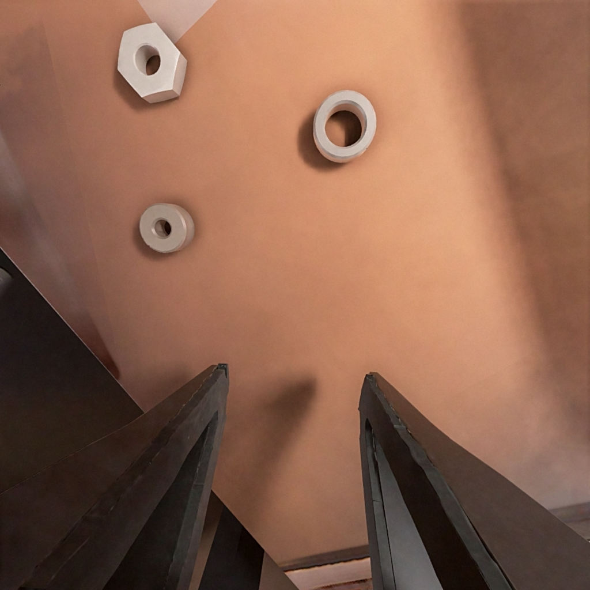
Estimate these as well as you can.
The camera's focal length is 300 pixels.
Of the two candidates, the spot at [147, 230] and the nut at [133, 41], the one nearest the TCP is the spot at [147, 230].
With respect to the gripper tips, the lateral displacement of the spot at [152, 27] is 2 in left.
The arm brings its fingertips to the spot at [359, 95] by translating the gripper 1 in right, 3 in up and 2 in forward.
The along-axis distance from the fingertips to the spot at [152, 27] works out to 2 in.
